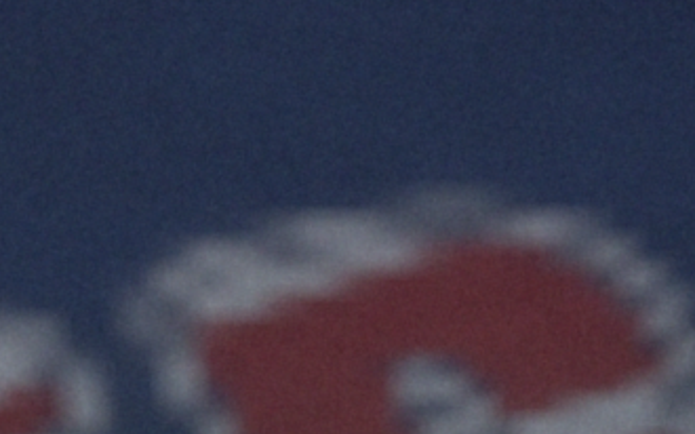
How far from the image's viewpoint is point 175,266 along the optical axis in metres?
0.076

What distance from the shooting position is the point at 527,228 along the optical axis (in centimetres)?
7.5

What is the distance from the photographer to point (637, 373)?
0.084 metres

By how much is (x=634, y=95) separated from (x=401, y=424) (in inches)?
1.02

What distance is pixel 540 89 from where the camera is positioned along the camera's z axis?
0.226 ft

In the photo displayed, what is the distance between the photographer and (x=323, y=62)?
67mm

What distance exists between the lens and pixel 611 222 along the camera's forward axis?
0.247 ft

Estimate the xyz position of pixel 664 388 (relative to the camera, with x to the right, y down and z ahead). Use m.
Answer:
(0.017, 0.009, 0.085)

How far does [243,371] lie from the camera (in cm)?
8.2

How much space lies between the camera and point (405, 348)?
8.2cm

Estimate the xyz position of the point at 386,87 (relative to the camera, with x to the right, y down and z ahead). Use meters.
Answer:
(0.002, -0.006, 0.068)

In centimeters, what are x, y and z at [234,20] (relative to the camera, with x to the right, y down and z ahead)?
(-0.5, -0.8, 6.5)

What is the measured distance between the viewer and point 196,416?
8.5 centimetres

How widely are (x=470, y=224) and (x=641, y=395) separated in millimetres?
17
